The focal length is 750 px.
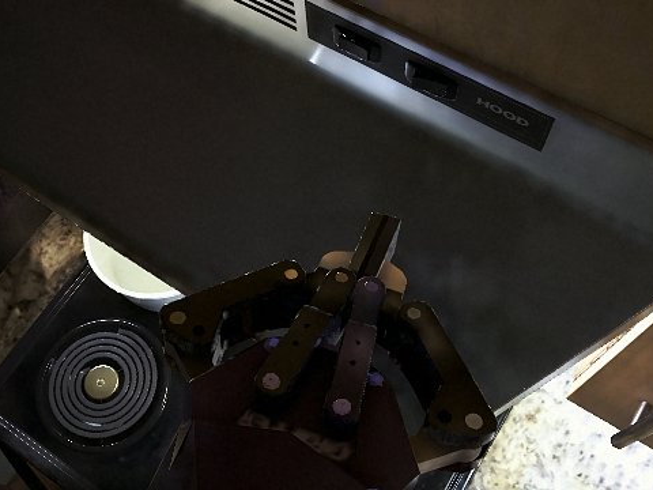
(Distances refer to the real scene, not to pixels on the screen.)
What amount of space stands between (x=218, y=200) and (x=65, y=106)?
0.128 meters

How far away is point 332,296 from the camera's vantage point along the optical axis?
0.282m

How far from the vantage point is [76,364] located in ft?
4.182

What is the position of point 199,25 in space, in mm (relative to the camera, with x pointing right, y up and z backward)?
(-80, 139, -468)

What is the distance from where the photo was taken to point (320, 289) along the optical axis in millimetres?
284

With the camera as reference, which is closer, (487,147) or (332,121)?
(487,147)

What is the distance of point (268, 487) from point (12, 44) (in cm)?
41.1

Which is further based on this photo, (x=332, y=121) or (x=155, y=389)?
(x=155, y=389)

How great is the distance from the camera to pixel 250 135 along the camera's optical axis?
453 mm

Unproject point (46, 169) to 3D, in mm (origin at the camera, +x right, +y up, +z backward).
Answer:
(-185, 50, -487)

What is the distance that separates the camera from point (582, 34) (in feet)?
1.028

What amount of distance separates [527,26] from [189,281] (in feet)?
0.805

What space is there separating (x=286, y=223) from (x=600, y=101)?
0.614 ft

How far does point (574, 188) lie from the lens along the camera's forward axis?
0.397 meters

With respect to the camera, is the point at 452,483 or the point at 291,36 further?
the point at 452,483

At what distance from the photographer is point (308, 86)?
447 mm

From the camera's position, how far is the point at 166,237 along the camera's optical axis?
18.17 inches
